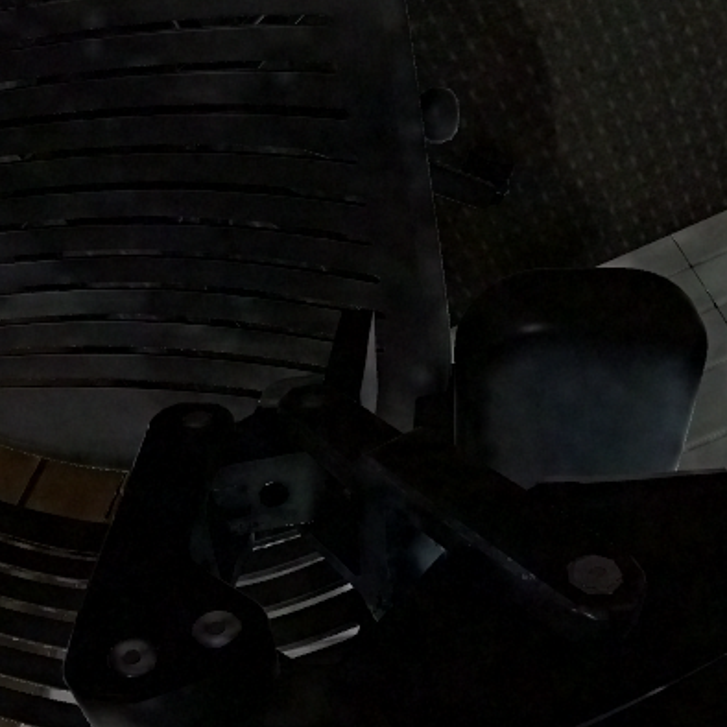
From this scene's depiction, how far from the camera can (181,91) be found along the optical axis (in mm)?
371

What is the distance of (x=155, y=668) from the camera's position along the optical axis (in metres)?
0.067

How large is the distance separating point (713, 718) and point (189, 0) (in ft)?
1.253

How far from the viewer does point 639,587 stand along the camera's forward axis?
6.9 centimetres

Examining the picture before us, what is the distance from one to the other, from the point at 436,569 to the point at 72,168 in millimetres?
417

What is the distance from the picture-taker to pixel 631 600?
0.067m

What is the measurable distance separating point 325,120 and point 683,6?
1.908ft

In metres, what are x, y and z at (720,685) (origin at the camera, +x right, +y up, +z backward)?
(0.022, -0.022, -0.038)

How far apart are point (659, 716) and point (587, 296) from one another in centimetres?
10.4

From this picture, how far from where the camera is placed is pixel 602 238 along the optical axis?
0.873m

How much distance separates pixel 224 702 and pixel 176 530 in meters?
0.024

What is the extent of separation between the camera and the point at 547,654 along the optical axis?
6.9 cm

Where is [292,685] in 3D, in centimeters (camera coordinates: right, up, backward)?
(-0.9, -3.7, -7.5)

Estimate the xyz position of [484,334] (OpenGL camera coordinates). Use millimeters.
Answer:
(24, 6, -138)

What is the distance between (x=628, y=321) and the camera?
0.427 feet

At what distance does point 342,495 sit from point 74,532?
1.305 ft

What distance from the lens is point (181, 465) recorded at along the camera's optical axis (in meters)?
0.099

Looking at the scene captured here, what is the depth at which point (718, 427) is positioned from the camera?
0.484 m
